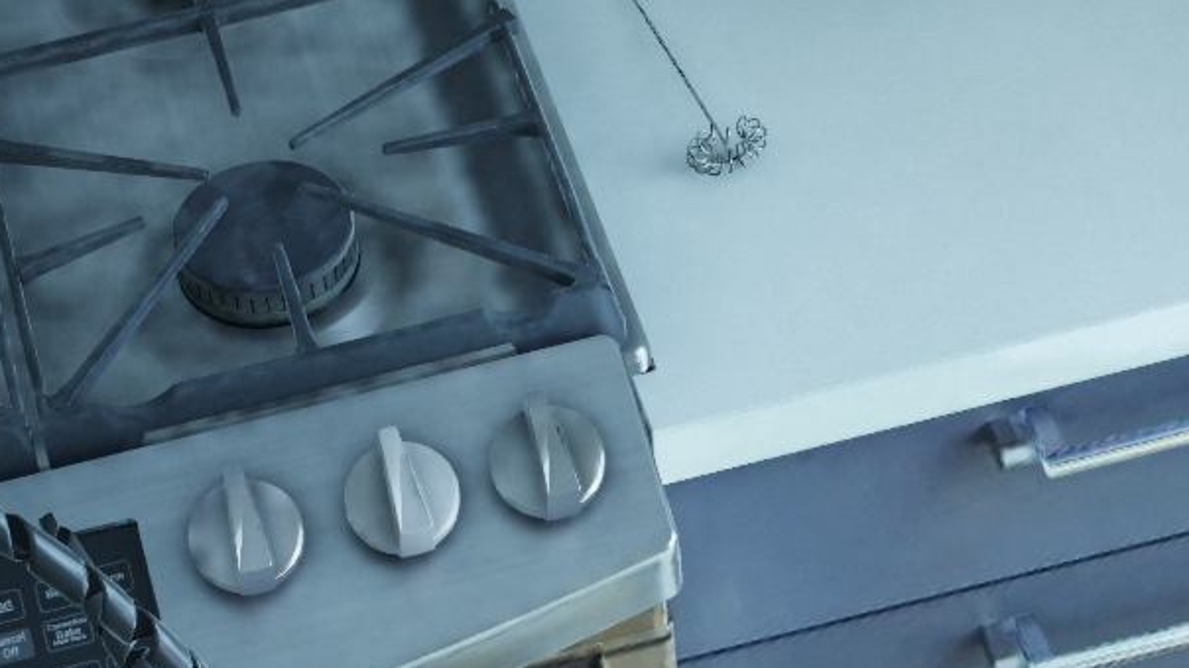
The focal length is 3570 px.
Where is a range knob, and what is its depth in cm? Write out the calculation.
Position in the image: (422, 503)
Edge pixels: (354, 466), (449, 529)
Size in the image = √((449 - 354)² + (529 - 466)²) = 114 px
Real size ≈ 5.2 cm
Depth = focal length · real size / size in the image = 3570 · 5.2 / 114 = 162.8 cm
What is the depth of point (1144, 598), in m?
1.866
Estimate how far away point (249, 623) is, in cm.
159.2
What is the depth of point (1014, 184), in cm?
172.7
